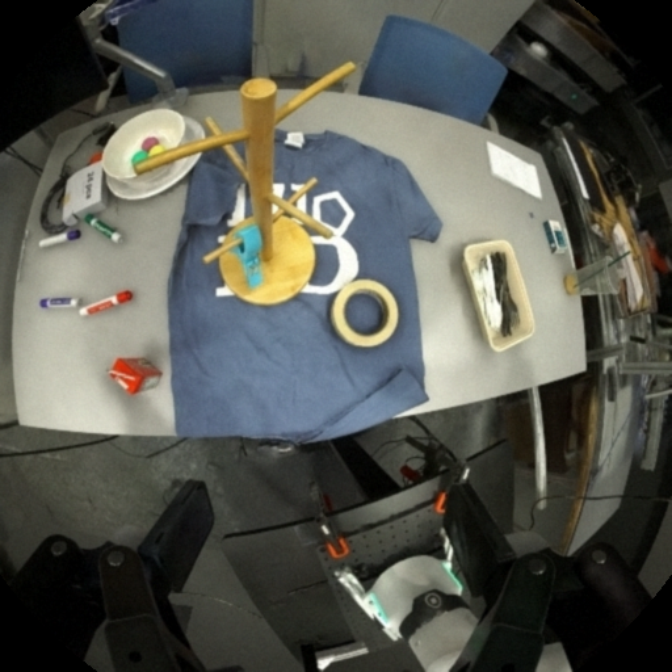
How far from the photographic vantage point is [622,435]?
0.735 m

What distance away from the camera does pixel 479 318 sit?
0.536 metres

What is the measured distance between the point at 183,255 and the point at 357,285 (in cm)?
30.6

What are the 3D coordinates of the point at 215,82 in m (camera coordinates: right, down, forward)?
(-0.433, -0.916, 0.666)

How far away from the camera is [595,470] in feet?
2.215

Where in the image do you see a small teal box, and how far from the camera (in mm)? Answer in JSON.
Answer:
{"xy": [558, 246], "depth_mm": 611}

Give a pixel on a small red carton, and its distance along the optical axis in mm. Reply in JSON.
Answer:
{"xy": [137, 368], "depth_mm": 351}

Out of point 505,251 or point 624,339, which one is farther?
point 624,339

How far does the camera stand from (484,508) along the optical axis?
0.218 feet

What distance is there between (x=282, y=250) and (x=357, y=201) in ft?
0.587

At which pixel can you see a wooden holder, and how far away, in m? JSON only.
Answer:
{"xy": [281, 272], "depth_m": 0.454}

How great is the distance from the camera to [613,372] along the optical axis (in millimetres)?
635

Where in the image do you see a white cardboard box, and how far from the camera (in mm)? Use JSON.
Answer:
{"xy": [84, 180], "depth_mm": 361}

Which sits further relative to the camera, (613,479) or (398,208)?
(613,479)

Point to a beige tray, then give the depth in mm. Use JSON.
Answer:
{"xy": [513, 285], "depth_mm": 544}

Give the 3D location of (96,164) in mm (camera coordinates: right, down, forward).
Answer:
(-505, -361, 367)

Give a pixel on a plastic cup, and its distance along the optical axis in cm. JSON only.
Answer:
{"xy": [596, 280], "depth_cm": 50.7}

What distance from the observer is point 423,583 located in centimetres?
32.8

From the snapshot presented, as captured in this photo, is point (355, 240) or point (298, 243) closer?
point (298, 243)

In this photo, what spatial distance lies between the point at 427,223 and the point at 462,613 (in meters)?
0.695

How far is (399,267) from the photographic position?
0.512 metres

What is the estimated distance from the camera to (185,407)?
1.371 ft

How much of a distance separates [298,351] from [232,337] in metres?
0.111
